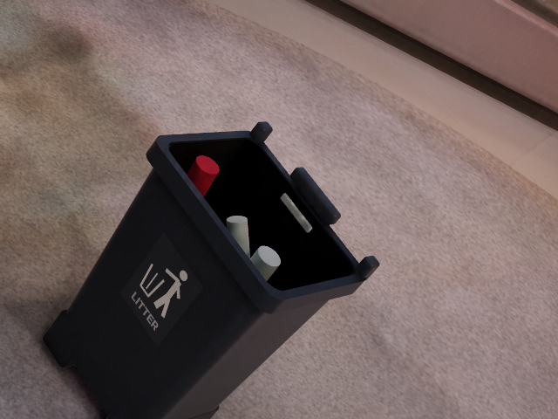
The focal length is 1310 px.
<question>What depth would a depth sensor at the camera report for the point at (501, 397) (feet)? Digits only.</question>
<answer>7.2</answer>
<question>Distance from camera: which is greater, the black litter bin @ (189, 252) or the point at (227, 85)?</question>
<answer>point at (227, 85)</answer>
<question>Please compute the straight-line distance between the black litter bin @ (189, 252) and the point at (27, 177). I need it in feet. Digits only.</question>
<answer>1.6</answer>
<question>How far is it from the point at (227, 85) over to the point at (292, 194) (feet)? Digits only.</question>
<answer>2.9</answer>
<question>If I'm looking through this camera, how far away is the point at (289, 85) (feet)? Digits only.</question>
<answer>8.4</answer>
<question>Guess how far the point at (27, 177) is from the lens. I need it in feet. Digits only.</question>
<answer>6.0</answer>
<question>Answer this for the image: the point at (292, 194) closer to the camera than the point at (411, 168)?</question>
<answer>yep</answer>
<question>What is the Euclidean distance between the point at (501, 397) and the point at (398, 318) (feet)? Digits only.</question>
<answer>0.7</answer>
